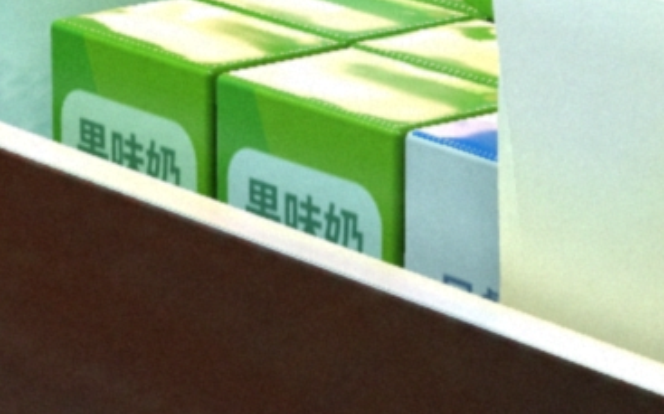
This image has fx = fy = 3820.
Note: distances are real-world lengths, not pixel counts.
Q1. Tell me the distance between pixel (234, 107) and pixel (47, 112).
A1. 10.2 centimeters.

Q2. does pixel (47, 112) exceed 39 centimeters in distance from the camera
True or false?
A2. True.

Q3. Determine whether pixel (15, 178) is located at a distance greater than 50 centimeters from the camera. True or false?
A3. True.

Q4. Measure the straight-line distance from pixel (335, 290) to pixel (96, 340).
A4. 9.5 centimeters.

Q5. how far pixel (93, 241) from pixel (15, 178)
A5. 3.3 centimeters.

